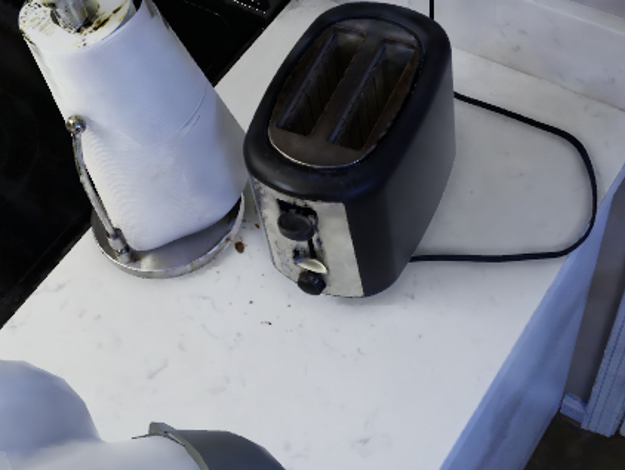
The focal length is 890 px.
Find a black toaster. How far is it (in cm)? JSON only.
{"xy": [339, 175], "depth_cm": 77.8}
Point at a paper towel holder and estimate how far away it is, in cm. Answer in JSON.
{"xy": [119, 252], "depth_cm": 95.9}
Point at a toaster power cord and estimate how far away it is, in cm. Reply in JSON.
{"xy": [495, 108], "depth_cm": 103.4}
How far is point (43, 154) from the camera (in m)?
1.091
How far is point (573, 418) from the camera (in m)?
1.794
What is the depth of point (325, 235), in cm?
82.4
